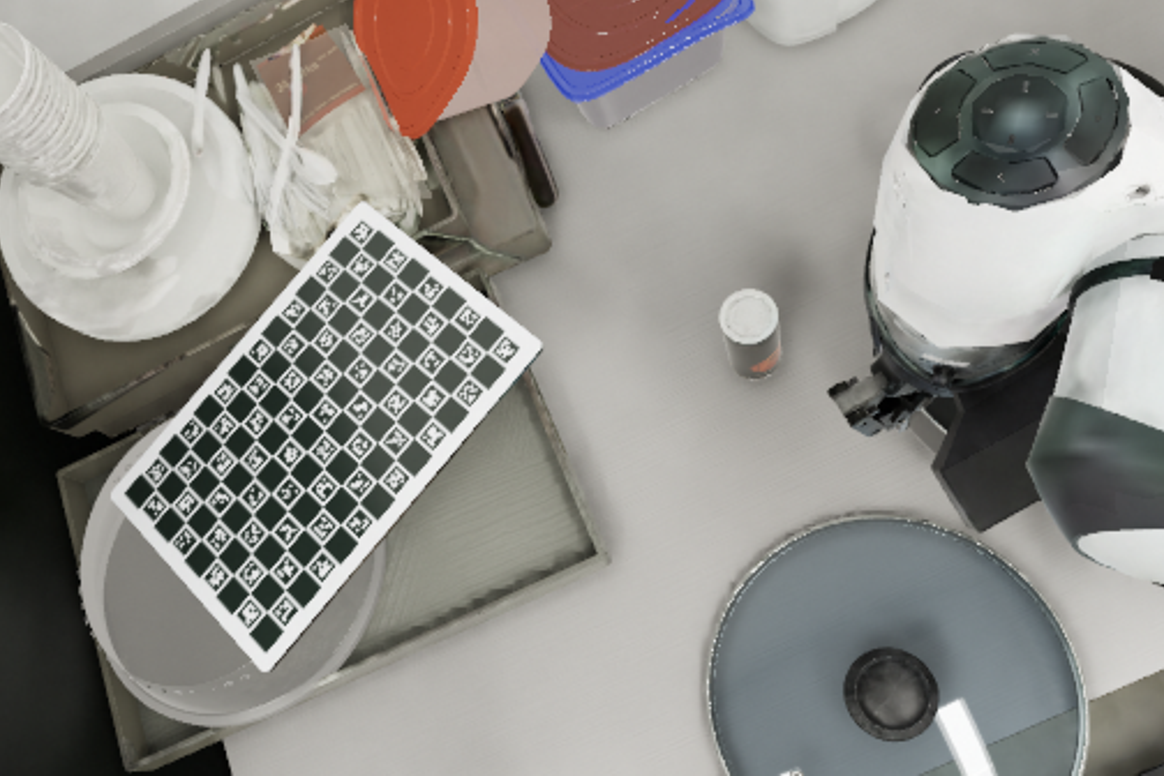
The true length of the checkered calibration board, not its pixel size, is 30 centimeters.
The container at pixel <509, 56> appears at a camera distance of 86 centimeters.
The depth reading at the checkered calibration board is 83 centimeters.
